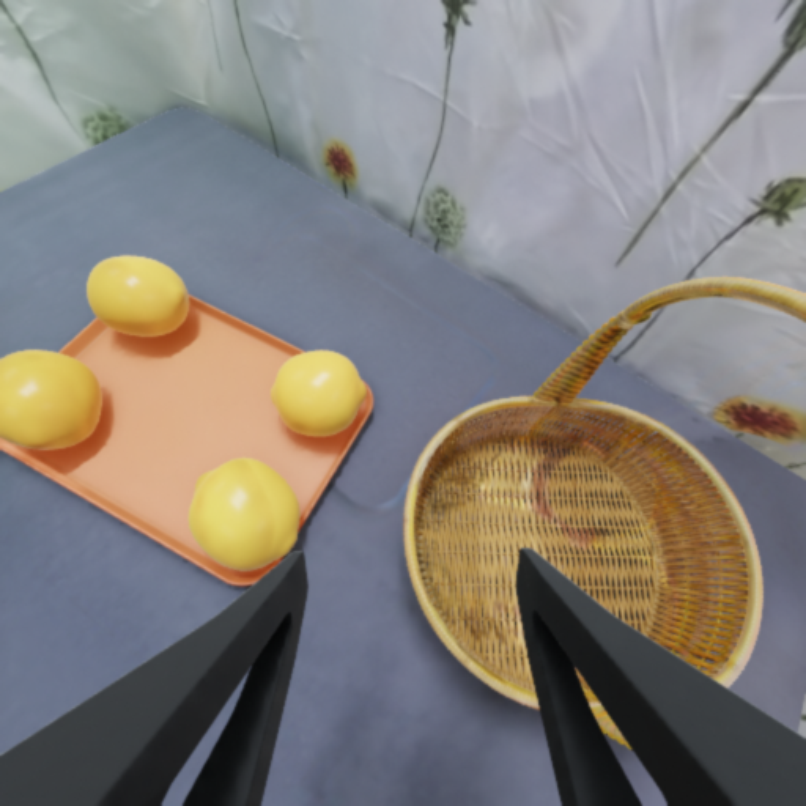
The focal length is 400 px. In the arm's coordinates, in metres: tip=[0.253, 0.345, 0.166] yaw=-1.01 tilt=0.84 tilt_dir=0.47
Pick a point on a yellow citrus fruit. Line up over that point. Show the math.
Yellow citrus fruit: pixel (317, 381)
Going straight down, the gripper lands at: (379, 586)
Gap right in the picture ≈ -0.059 m
Gap up in the picture ≈ 0.152 m
Picture right, in the arm's axes = (cos(yaw), sin(yaw)) = (cos(-1.01), sin(-1.01)) = (0.532, -0.847)
Picture up, in the arm's axes = (-sin(yaw), cos(yaw)) = (0.847, 0.532)
Move = gap right × picture right + gap up × picture up = -0.059 × (0.532, -0.847) + 0.152 × (0.847, 0.532) = (0.097, 0.131) m
Target = tip + move = (0.253, 0.345) + (0.097, 0.131) = (0.350, 0.476) m
Distance to move = √(0.097² + 0.131²) = 0.163 m
Lined up before moving (within 0.02 m)? 0.163 ≥ 0.02, so no
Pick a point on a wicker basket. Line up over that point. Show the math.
Wicker basket: pixel (562, 389)
Going straight down, the gripper lands at: (379, 586)
Gap right in the picture ≈ 0.138 m
Gap up in the picture ≈ 0.144 m
Picture right, in the arm's axes = (cos(yaw), sin(yaw)) = (cos(-1.01), sin(-1.01)) = (0.532, -0.847)
Picture up, in the arm's axes = (-sin(yaw), cos(yaw)) = (0.847, 0.532)
Move = gap right × picture right + gap up × picture up = 0.138 × (0.532, -0.847) + 0.144 × (0.847, 0.532) = (0.195, -0.040) m
Target = tip + move = (0.253, 0.345) + (0.195, -0.040) = (0.448, 0.305) m
Distance to move = √(0.195² + (-0.040)²) = 0.199 m
Lined up before moving (within 0.02 m)? 0.199 ≥ 0.02, so no
